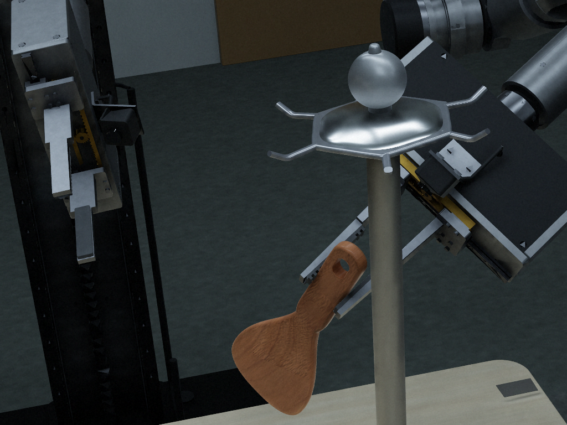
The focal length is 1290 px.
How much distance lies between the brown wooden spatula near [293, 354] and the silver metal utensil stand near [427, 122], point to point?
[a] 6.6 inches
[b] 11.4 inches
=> b
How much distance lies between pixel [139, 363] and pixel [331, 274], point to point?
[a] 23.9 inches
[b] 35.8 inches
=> b
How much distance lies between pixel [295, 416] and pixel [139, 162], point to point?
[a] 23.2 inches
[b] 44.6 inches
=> a
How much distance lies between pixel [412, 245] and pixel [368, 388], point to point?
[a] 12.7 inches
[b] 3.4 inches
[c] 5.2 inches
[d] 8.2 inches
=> a
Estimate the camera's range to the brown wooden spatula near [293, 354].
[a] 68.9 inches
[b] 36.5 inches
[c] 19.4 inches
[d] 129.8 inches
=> b
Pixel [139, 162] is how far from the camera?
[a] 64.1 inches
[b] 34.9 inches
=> a
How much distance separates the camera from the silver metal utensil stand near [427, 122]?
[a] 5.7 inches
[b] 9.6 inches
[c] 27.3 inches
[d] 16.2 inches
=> c
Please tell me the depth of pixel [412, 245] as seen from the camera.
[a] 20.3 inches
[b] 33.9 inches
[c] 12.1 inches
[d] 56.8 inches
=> b
